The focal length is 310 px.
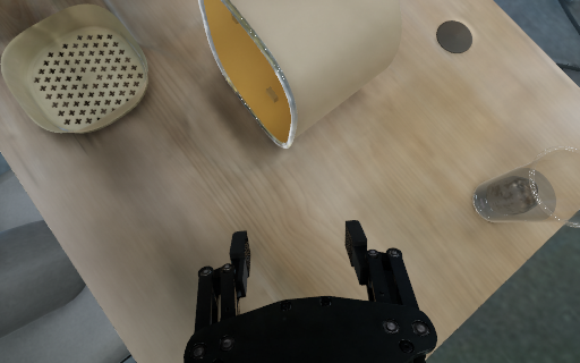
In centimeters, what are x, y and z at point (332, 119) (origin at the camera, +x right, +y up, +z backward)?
(5.0, 7.3, -35.9)

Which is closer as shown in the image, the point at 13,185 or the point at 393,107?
the point at 393,107

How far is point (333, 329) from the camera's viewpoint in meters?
0.11

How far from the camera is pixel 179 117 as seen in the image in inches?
13.71

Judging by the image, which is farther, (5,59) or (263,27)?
(5,59)

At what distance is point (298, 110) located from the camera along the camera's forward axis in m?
0.24

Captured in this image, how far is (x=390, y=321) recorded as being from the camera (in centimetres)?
11.4

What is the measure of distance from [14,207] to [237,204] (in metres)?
0.60

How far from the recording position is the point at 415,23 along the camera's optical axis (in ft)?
1.29

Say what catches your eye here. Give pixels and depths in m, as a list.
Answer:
- cream perforated strainer tray [59,68]: 0.347 m
- clear plastic cup [535,207]: 0.263 m

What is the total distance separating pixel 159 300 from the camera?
0.31 m

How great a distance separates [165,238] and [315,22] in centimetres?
25.0

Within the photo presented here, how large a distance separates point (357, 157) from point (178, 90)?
0.22 metres

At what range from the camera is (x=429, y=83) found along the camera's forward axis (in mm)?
376

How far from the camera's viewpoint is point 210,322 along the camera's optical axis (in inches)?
4.82

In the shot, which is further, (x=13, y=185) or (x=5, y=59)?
(x=13, y=185)

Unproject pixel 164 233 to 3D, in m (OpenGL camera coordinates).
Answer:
(-0.132, -0.054, -0.321)

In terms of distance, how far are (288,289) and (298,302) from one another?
203 millimetres
